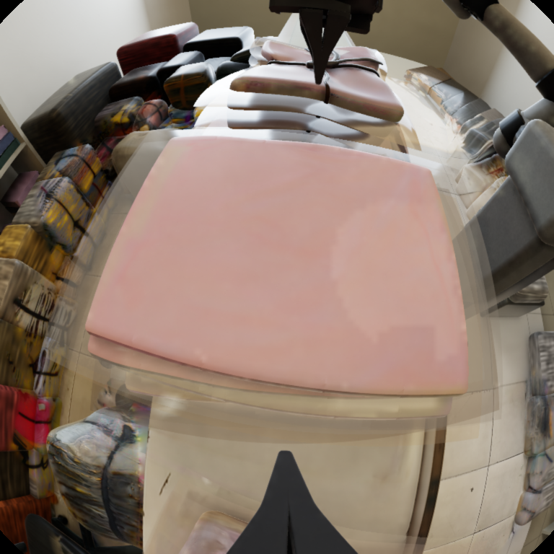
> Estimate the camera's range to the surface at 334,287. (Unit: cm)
Looks like 17.9 centimeters.
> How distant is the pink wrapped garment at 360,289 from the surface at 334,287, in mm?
That's roughly 19 millimeters.
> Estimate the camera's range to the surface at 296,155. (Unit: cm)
Roughly 23.8 centimeters.
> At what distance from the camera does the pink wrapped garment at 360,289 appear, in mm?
It's roughly 178 millimeters from the lens.
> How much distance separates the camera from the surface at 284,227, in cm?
It's about 20.0 centimeters away.
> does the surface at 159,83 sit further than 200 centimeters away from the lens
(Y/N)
N
